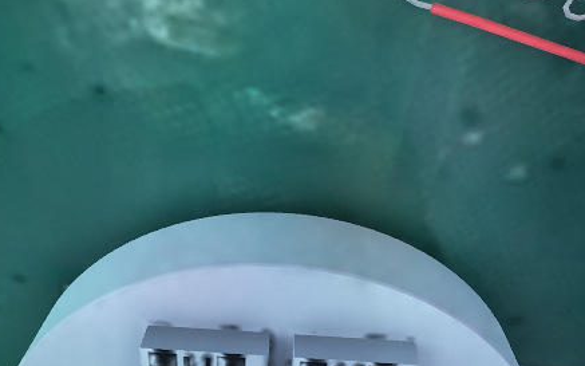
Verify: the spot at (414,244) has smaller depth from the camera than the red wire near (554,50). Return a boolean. False
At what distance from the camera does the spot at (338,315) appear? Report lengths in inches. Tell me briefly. The depth of the spot at (338,315) is 3.3 inches.
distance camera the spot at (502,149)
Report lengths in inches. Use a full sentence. The distance between the lens and the spot at (502,149) is 3.6 inches.
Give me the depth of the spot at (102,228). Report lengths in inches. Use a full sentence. The distance between the lens and the spot at (102,228) is 4.1 inches.
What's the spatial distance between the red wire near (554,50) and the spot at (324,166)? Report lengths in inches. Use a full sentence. Measured point to point, the red wire near (554,50) and the spot at (324,166) are 1.6 inches apart.
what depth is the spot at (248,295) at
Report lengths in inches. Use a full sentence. Measured from the camera, the spot at (248,295) is 3.3 inches away.
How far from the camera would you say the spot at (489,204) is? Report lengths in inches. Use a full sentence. The spot at (489,204) lies at roughly 3.8 inches from the camera.
